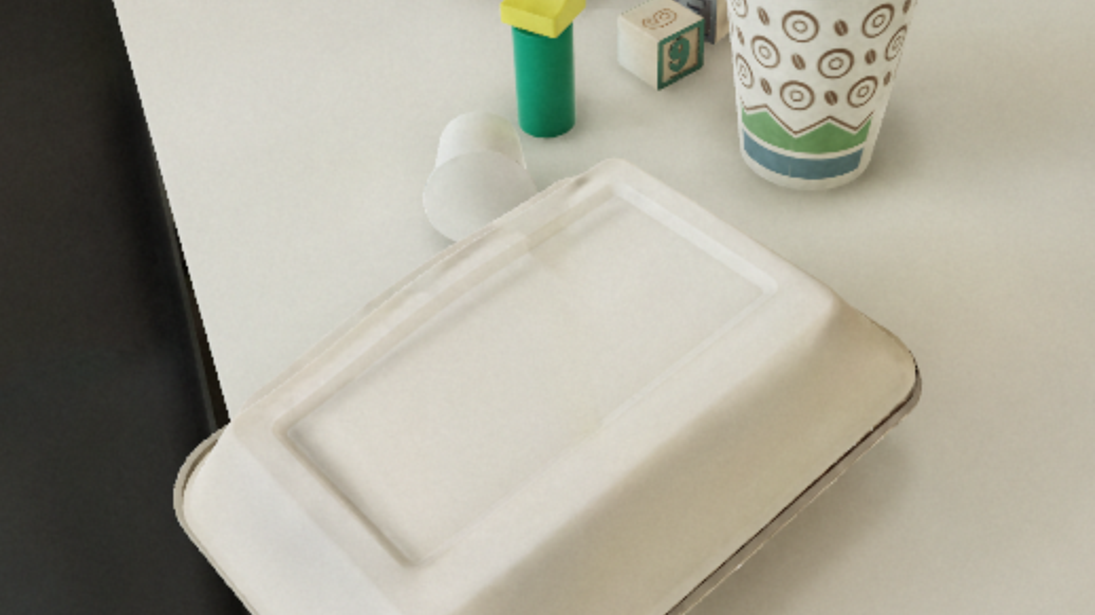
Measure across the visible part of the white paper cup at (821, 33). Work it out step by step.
Actual span ≈ 7.5 cm
Edges: (727, 2), (900, 59)
Span in pixels = √((900 - 727)² + (59 - 2)²) = 182 px
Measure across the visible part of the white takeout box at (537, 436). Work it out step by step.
Actual span ≈ 14.4 cm
Edges: (401, 279), (688, 610)
Span in pixels = √((688 - 401)² + (610 - 279)²) = 438 px
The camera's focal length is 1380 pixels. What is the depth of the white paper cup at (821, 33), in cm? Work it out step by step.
Depth = focal length · actual span / span in pixels = 1380 · 7.5 / 182 = 56.9 cm
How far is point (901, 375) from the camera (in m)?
0.46
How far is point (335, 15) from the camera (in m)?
0.76
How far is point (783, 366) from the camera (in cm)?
44.1
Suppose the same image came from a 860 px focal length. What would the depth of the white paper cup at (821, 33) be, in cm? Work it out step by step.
Depth = focal length · actual span / span in pixels = 860 · 7.5 / 182 = 35.4 cm
